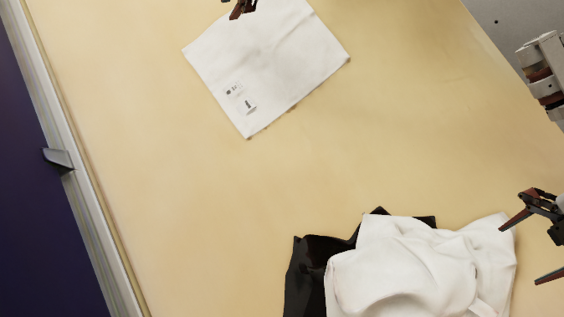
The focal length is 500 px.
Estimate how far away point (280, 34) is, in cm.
114.7
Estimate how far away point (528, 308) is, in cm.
90.6
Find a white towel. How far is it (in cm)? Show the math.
Pixel: (245, 66)
Edge pixels: (213, 96), (317, 15)
Apparent span = sqrt((317 - 213)^2 + (96 - 15)^2) = 132 px
Physical span: about 30.1 cm
Distance = focal length * physical span / apparent span = 500 * 30.1 / 132 = 114.0 cm
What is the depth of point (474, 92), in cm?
102.2
